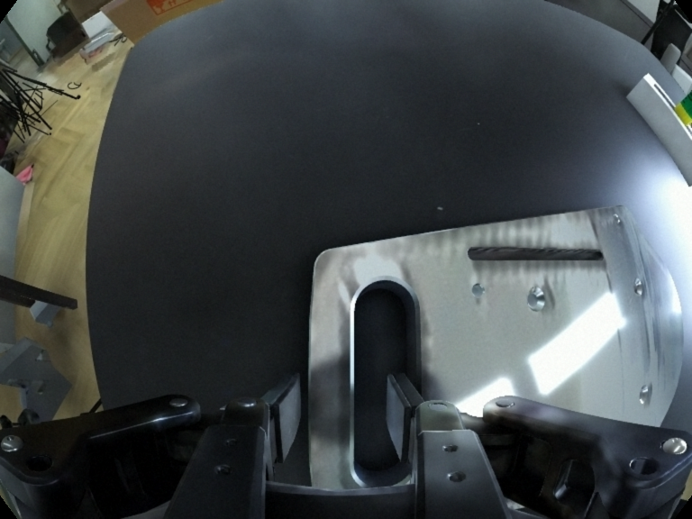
Prompt: Looking at this photo, is the surface at <453, 192> farther from the camera than the surface at <391, 417>? (Y/N)
Response: Y

Prompt: Looking at this photo, is the surface at <230, 395> farther from the camera than the surface at <342, 191>? (Y/N)
Response: N

Prompt: Looking at this photo, is the surface at <578, 268> farther from the camera than the surface at <324, 469>? (Y/N)
Response: Y

Prompt: Tell me the distance between the camera and the surface at <632, 389>. (Unit: centimetres)
Response: roughly 9.9 cm

Prompt: Can you measure the surface at <230, 395> to the surface at <578, 268>? (Unit: centimetres)
Response: roughly 19.1 cm

